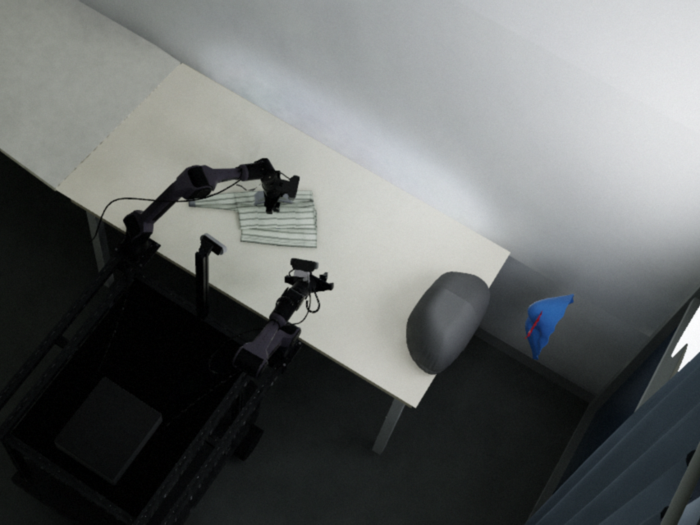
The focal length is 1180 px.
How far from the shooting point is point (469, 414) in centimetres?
476.4

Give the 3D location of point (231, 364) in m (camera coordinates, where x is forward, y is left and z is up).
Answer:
(3.958, 0.399, -0.343)

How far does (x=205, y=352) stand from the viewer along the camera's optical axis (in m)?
3.97

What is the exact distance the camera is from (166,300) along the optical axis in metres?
4.03

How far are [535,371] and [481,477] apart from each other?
517mm

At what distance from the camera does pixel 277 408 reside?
469.0 cm

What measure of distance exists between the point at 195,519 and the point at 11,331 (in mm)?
1063

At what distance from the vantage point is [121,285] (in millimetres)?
4017

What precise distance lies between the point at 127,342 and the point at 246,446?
0.76 m

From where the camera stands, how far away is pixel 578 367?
467.2 centimetres

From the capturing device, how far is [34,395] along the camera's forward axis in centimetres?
381.6

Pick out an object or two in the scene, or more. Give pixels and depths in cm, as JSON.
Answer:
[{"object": "grey rounded dome", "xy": [441, 312], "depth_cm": 381.7}]

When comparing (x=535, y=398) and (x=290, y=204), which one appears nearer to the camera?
(x=290, y=204)

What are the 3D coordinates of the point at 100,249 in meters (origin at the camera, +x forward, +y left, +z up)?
(4.510, 0.954, 0.049)

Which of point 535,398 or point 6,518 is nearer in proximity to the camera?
point 6,518

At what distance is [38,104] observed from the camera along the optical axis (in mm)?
4290

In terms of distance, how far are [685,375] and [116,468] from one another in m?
1.92

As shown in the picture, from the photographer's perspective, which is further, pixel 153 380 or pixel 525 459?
pixel 525 459
